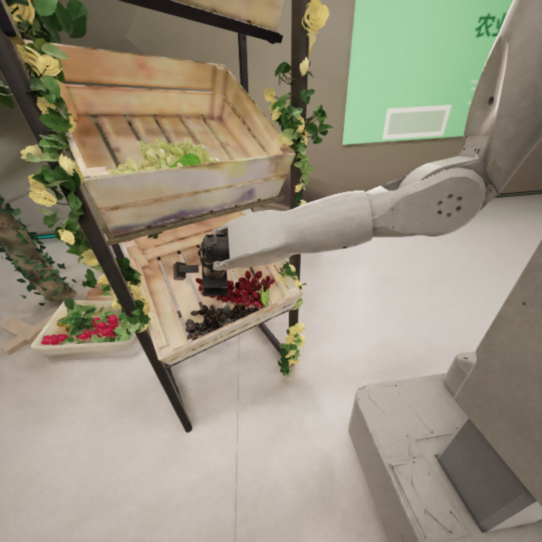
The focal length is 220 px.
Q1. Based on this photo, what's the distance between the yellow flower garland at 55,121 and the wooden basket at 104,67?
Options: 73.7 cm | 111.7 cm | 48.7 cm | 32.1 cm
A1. 32.1 cm

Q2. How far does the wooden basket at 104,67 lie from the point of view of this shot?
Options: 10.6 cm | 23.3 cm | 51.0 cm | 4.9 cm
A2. 51.0 cm

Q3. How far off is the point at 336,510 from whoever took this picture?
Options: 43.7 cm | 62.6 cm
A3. 62.6 cm

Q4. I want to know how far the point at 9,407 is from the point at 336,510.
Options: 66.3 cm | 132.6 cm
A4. 132.6 cm

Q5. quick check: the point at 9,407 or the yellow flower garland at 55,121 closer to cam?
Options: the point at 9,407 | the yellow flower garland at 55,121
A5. the yellow flower garland at 55,121

